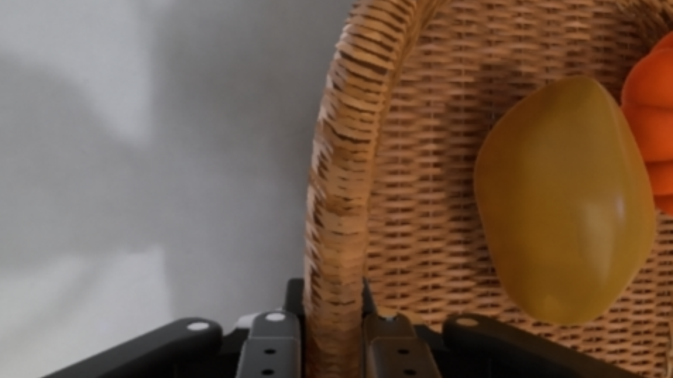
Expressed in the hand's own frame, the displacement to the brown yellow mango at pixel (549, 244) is 7.9 centimeters to the right, 1.7 centimeters up and 1.7 centimeters forward.
